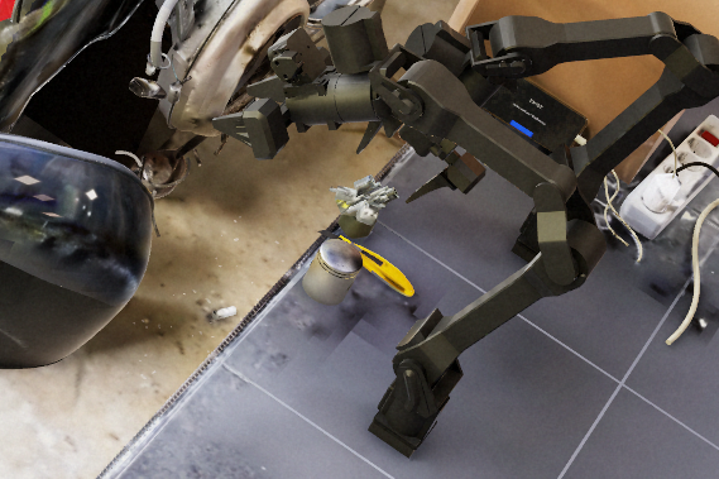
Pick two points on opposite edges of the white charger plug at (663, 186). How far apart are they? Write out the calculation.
Actual span ~ 5.9 cm
Edge pixels: (649, 208), (673, 173)
Apparent span = sqrt((673 - 649)**2 + (208 - 173)**2) = 42 px
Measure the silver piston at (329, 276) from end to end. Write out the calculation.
Actual span ~ 8.5 cm
Edge pixels: (316, 301), (348, 242)
Apparent span = sqrt((348 - 316)**2 + (301 - 242)**2) = 67 px
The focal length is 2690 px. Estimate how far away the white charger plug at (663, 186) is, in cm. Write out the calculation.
Distance = focal length * actual span / apparent span = 2690 * 5.9 / 42 = 377.9 cm
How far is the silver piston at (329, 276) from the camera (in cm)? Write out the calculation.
Distance = focal length * actual span / apparent span = 2690 * 8.5 / 67 = 341.3 cm
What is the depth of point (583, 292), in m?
3.62
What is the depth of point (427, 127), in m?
3.01
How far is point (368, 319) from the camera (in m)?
3.41
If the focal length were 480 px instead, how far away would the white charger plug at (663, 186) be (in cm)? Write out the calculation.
Distance = focal length * actual span / apparent span = 480 * 5.9 / 42 = 67.4 cm
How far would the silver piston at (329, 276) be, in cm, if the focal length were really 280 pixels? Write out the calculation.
Distance = focal length * actual span / apparent span = 280 * 8.5 / 67 = 35.5 cm
